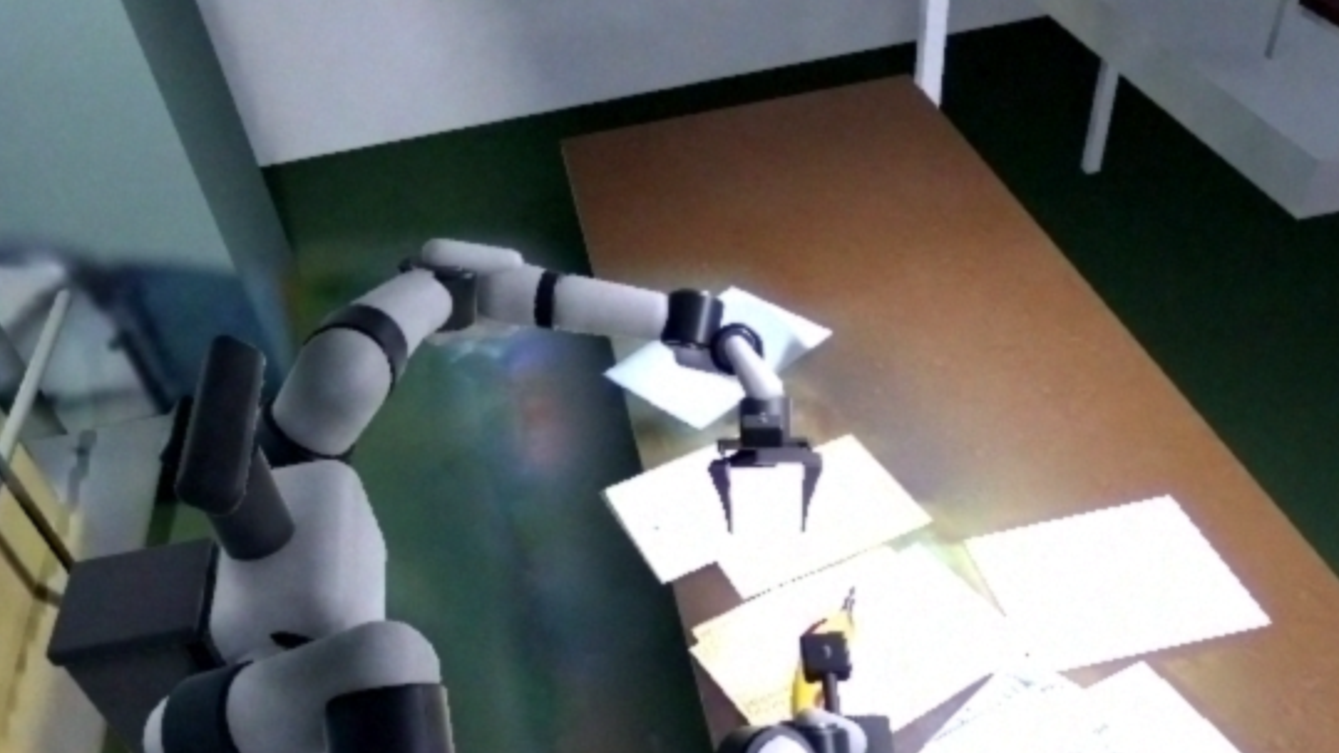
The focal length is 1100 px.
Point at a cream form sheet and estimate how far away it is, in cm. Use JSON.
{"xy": [793, 557], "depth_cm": 139.2}
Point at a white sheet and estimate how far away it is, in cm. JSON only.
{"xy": [1141, 580], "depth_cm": 130.0}
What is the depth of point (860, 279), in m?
1.80
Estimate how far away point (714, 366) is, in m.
1.19
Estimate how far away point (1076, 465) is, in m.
1.45
